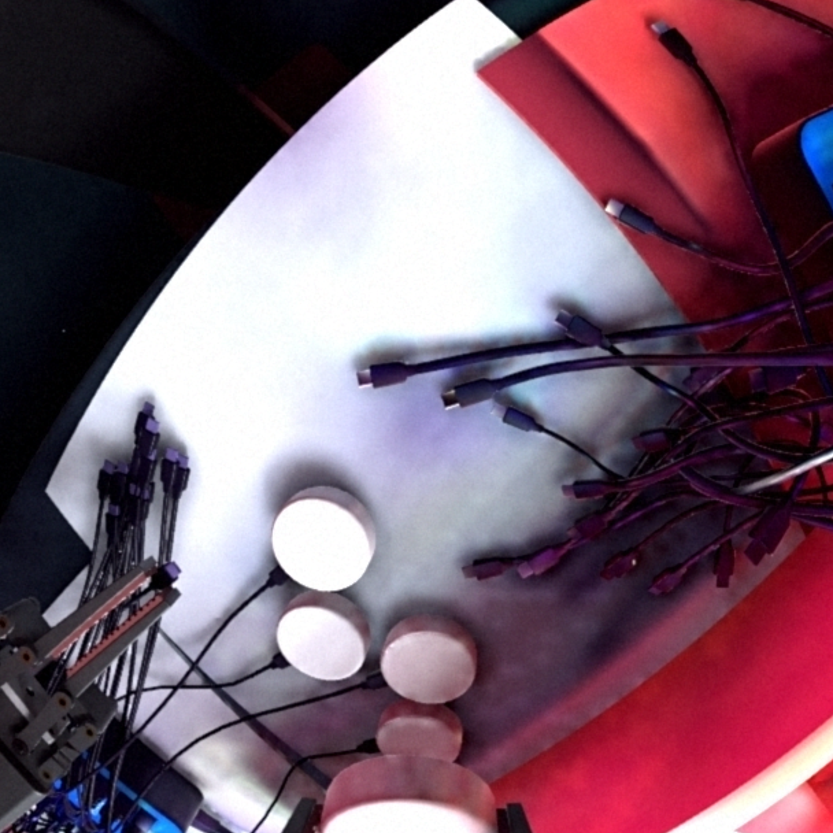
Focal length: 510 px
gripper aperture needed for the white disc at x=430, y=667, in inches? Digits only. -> 2
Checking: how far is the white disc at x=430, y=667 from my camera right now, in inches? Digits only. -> 10
